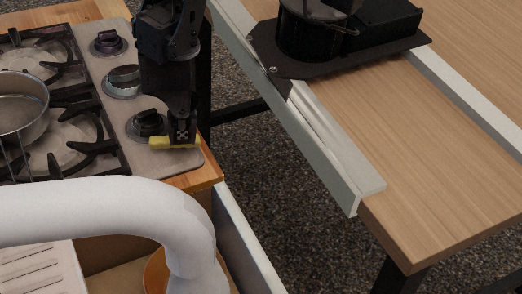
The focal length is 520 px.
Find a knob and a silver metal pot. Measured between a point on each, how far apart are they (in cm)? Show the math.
Knob: at (150, 124), depth ≈ 55.6 cm
Silver metal pot: at (25, 120), depth ≈ 53.8 cm
Difference across the image ≈ 12.5 cm
Depth difference = 55.6 − 53.8 = 1.8 cm
Total distance = √(difference across the image² + depth difference²) = √(12.5² + 1.8²) = 12.6 cm
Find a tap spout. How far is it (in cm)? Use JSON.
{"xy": [184, 244], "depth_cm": 23.7}
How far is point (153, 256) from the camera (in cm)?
54.4
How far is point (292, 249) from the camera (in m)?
1.12
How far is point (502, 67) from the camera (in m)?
0.72
